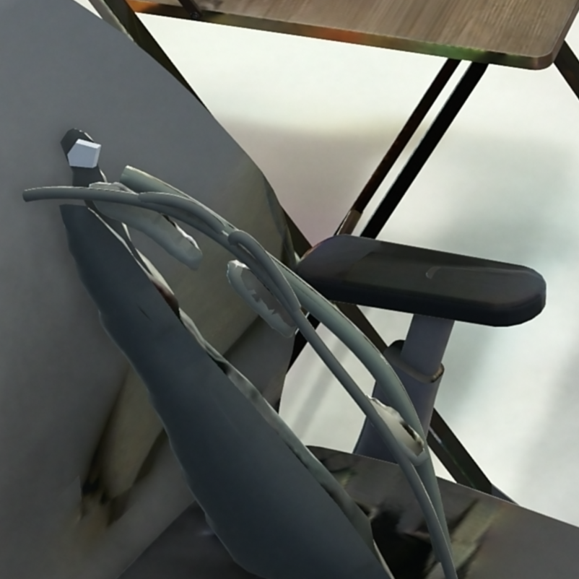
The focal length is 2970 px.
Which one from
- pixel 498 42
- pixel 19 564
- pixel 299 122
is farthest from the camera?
pixel 299 122

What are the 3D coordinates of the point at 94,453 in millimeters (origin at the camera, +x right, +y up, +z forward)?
(-171, -143, 2595)

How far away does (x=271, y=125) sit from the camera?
13.081 ft

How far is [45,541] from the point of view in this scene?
8.446 ft

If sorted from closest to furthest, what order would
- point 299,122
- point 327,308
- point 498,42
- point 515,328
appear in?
1. point 327,308
2. point 498,42
3. point 515,328
4. point 299,122

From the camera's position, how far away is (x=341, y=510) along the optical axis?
2.439m

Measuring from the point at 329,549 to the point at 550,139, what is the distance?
158.4 cm

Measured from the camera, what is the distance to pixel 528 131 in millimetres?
3955

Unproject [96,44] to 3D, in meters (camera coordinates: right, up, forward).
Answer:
(-0.159, 0.202, 2.447)

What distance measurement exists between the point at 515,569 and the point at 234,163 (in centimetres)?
42.3

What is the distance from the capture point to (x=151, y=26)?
13.795 ft

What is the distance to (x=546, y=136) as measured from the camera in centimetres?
394.4

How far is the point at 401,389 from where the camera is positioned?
2.405 metres

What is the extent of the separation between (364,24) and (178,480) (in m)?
0.476

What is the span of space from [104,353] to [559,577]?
433 millimetres

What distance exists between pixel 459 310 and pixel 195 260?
328 mm

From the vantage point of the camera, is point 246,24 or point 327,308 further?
point 246,24

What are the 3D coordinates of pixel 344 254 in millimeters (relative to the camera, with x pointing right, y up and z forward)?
(49, 31, 2661)

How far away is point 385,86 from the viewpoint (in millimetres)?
4058

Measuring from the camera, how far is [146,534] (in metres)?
2.677

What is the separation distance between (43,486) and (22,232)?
238 mm

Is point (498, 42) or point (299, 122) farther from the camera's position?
point (299, 122)

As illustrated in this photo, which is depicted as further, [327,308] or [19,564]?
[19,564]
